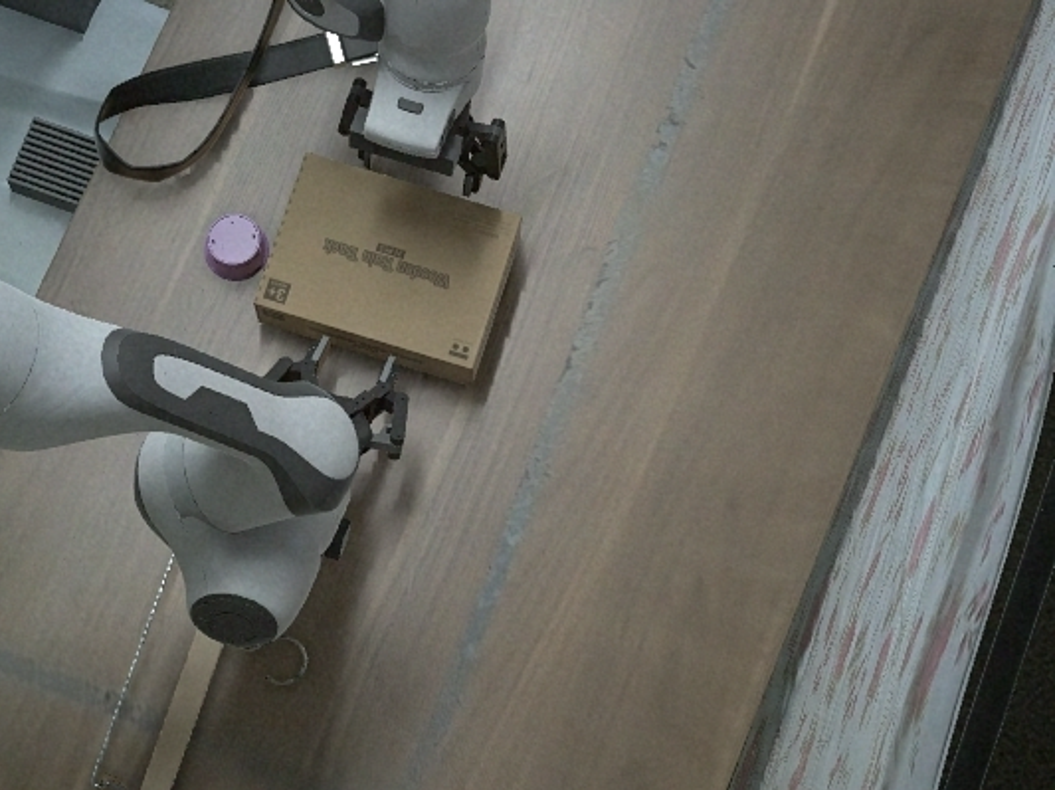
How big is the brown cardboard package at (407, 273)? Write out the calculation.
Actual span ≈ 20.2 cm
Edge pixels: (277, 234), (498, 301)
Apparent span = √((498 - 277)² + (301 - 234)²) = 231 px
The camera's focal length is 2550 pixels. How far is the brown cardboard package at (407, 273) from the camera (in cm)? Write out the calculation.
Distance from the camera = focal length × actual span / apparent span = 2550 × 20.2 / 231 = 223.0 cm
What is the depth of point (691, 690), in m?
2.18
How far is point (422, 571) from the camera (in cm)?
221.1
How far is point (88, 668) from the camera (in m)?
2.19
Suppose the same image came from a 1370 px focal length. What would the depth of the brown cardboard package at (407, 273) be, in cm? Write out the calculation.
Distance from the camera = focal length × actual span / apparent span = 1370 × 20.2 / 231 = 119.8 cm
